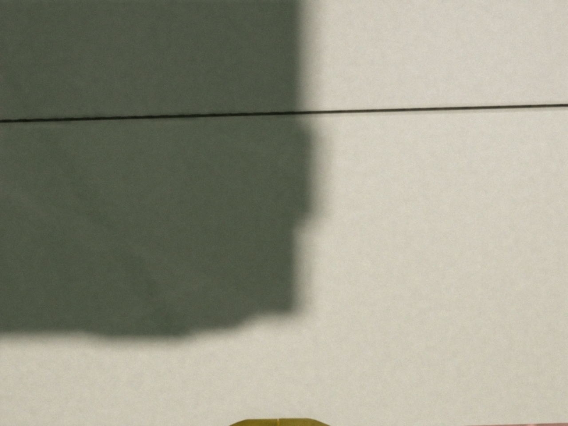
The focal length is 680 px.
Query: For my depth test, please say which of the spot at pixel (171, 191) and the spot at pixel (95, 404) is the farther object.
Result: the spot at pixel (95, 404)
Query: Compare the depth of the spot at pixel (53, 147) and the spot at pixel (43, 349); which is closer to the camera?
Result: the spot at pixel (53, 147)
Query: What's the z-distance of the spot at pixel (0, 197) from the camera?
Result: 129mm
